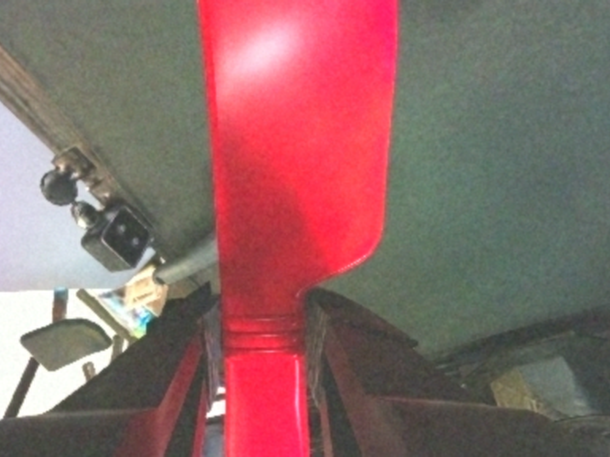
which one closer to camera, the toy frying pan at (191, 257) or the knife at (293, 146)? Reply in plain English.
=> The knife is in front.
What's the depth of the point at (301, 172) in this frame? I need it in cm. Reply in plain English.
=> The camera is 9.0 cm from the point at (301, 172).
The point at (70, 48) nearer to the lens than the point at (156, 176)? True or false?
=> True.
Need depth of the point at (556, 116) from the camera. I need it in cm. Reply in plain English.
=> Roughly 33.2 cm.
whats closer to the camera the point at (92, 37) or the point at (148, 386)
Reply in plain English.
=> the point at (148, 386)
